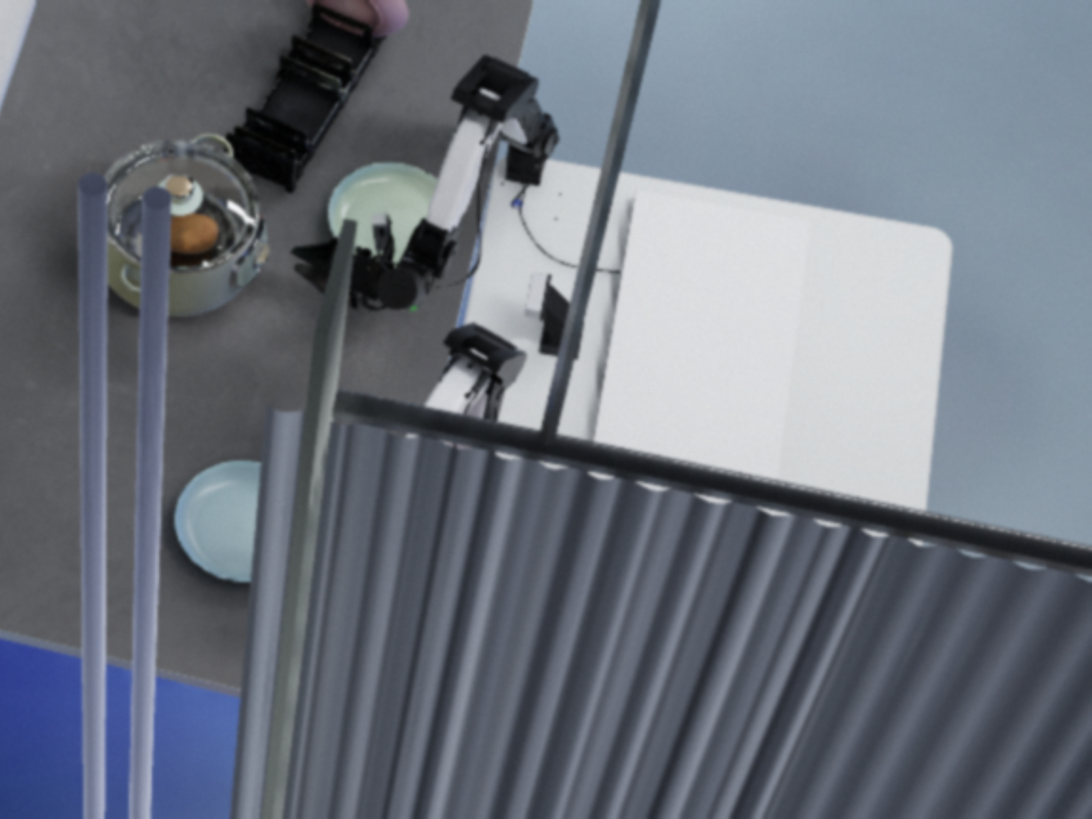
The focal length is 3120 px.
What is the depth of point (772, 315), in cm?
470.1
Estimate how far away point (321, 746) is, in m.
2.927
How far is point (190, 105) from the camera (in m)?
4.887
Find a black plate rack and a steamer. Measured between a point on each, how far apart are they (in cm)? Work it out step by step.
Black plate rack: pixel (328, 74), depth ≈ 484.2 cm
Steamer: pixel (184, 287), depth ≈ 458.6 cm
Gap across the image ≈ 39.8 cm
Depth gap = 484.2 − 458.6 = 25.6 cm
Distance = √(gap across the image² + depth gap²) = √(39.8² + 25.6²) = 47.3 cm
